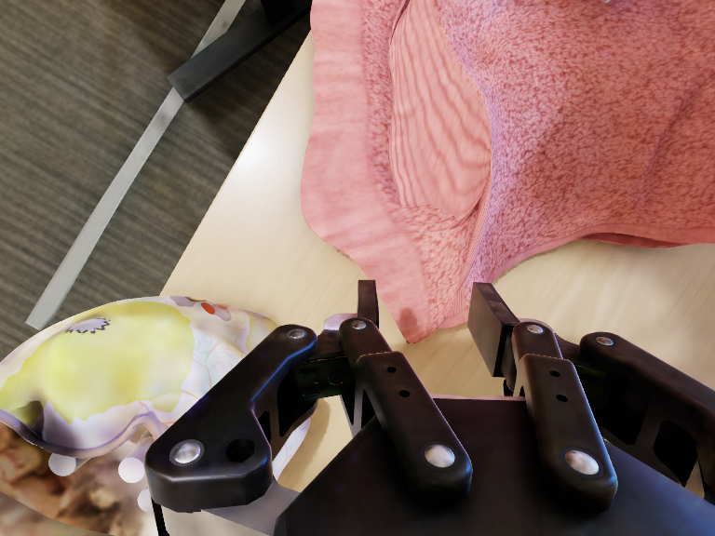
end effector lateral offset to the spot at (440, 126) (centimeters; positive means right) ... 2.5
finger-to-spot at (392, 213) gap (centimeters) ... 11.6
the spot at (245, 243) side relative to gripper (left/right) ... left
